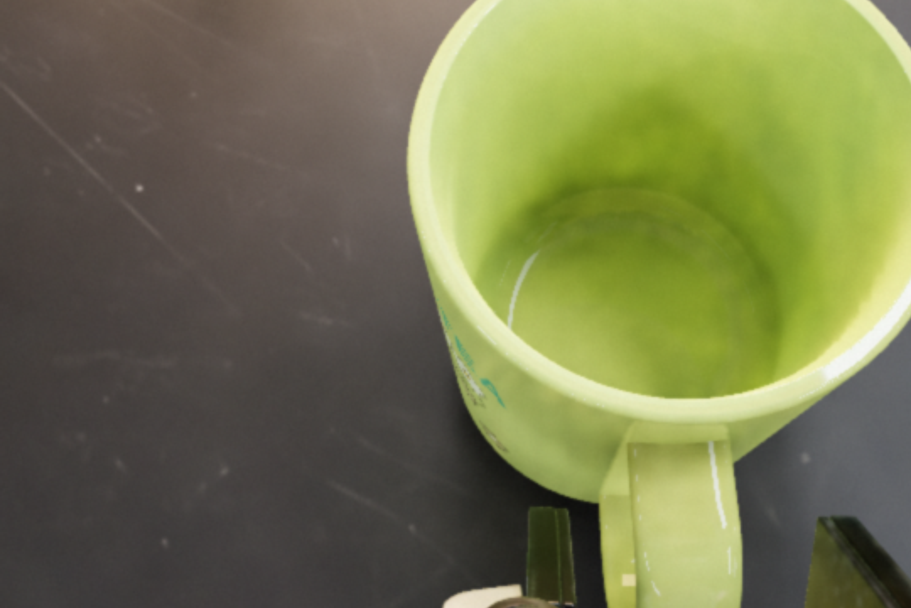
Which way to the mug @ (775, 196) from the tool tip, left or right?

My answer: right.

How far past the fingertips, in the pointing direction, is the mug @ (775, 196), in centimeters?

5.7 cm along the approach axis.

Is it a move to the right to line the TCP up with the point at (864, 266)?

Yes

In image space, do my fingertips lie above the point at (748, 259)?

No.

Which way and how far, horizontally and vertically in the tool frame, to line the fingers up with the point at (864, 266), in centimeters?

Shift 3.2 cm right and 5.0 cm up.

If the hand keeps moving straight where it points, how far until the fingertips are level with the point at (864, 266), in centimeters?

Roughly 1.4 cm ahead of the tips.

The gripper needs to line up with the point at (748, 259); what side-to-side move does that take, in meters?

0.025 m right, roughly.

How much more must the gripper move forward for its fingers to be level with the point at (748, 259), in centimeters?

7.7 cm.

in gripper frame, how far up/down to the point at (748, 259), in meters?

Go 0.043 m up.

